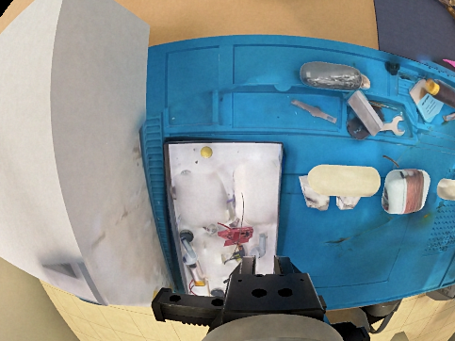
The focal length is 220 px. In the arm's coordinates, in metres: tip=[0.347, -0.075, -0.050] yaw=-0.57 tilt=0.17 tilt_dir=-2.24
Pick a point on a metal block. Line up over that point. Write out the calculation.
Metal block: at (367, 116)
Spot straight below the gripper: (264, 239)
Offset right in the picture ~ 0.087 m
Offset up in the picture ~ 0.116 m
Picture right, in the arm's axes = (cos(yaw), sin(yaw)) = (cos(-0.57), sin(-0.57)) = (0.842, -0.540)
Picture up, in the arm's axes = (-sin(yaw), cos(yaw)) = (0.540, 0.842)
Move = offset right * picture right + offset up * picture up = 0.087 * (0.842, -0.540) + 0.116 * (0.540, 0.842) = (0.136, 0.051) m
Goal = tip + move = (0.347, -0.075) + (0.136, 0.051) = (0.483, -0.024) m
Length of the move = sqrt(0.136**2 + 0.051**2) = 0.145 m
Already lined up (within 0.02 m)? 0.145 >= 0.02, so no
